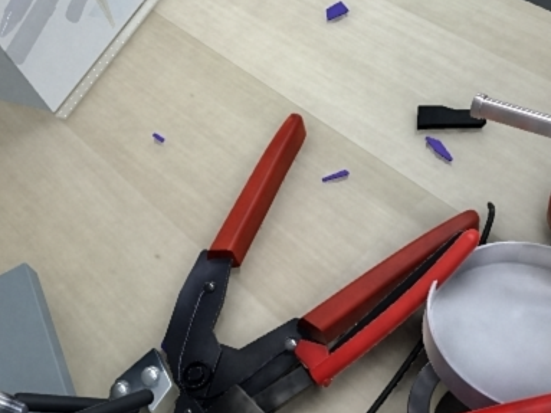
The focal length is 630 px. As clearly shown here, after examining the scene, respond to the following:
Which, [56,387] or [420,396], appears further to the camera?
[56,387]

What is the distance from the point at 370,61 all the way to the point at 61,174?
0.18 m

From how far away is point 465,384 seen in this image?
20.3 centimetres

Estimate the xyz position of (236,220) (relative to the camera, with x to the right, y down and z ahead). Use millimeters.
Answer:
(-17, 7, 288)

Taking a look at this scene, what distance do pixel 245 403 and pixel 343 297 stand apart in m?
0.06

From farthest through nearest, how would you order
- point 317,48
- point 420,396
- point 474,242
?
point 317,48 → point 474,242 → point 420,396

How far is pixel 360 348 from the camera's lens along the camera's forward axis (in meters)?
0.23

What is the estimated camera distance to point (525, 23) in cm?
34.4

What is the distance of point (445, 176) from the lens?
11.63 inches

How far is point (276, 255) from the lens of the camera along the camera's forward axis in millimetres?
291

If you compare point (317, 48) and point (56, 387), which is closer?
point (56, 387)

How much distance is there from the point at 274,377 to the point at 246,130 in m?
0.14

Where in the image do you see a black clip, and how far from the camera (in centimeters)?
(459, 118), 30.9 centimeters

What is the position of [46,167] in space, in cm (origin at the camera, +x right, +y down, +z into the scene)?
(-12.3, -2.0, 36.1)

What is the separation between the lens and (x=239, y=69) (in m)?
0.37

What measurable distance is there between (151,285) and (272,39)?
17.0 cm

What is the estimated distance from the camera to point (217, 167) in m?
0.33

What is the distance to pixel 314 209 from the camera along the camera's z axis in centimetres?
30.2
